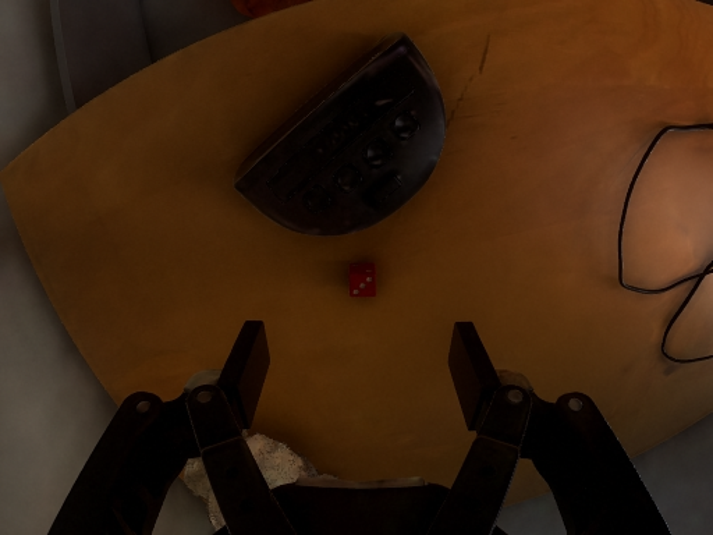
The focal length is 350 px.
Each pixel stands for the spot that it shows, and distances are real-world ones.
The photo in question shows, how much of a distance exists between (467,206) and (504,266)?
0.149 feet

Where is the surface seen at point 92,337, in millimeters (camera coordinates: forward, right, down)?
(222, -211, 56)

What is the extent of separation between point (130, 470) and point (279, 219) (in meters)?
0.110

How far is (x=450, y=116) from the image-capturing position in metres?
0.160

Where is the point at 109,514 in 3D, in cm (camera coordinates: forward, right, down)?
(5.0, -5.4, 5.4)

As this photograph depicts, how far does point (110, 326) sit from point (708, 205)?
0.470m

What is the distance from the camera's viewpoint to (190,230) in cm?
18.6

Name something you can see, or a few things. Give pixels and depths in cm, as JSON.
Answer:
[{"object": "black half-moon-shaped gadget", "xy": [333, 183], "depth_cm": 13.5}]

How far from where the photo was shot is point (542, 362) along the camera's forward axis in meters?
0.228

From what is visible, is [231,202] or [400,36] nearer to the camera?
[400,36]

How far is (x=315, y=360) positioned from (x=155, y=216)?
13.5 cm

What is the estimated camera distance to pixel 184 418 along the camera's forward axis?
0.086 m

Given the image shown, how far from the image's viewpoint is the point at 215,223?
0.604 ft

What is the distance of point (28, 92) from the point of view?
22.3 centimetres

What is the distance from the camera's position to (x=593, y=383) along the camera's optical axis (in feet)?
0.792

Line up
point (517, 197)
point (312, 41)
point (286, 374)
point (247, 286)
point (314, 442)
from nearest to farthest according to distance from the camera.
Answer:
1. point (312, 41)
2. point (517, 197)
3. point (247, 286)
4. point (286, 374)
5. point (314, 442)

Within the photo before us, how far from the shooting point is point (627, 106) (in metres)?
0.150
